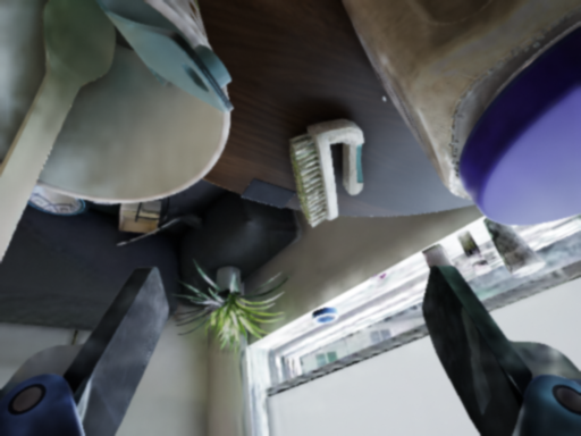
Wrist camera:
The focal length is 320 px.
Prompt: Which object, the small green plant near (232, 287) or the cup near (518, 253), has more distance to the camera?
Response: The small green plant.

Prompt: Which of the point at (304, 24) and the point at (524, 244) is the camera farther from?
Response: The point at (524, 244).

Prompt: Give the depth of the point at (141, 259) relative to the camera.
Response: Roughly 127.1 cm.

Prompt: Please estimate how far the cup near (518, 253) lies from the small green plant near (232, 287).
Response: Roughly 89.3 cm.

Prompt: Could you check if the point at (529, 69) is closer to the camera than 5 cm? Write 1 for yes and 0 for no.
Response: 0

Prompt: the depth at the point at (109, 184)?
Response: Roughly 13.9 cm.

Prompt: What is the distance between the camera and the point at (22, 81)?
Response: Roughly 12.7 cm.

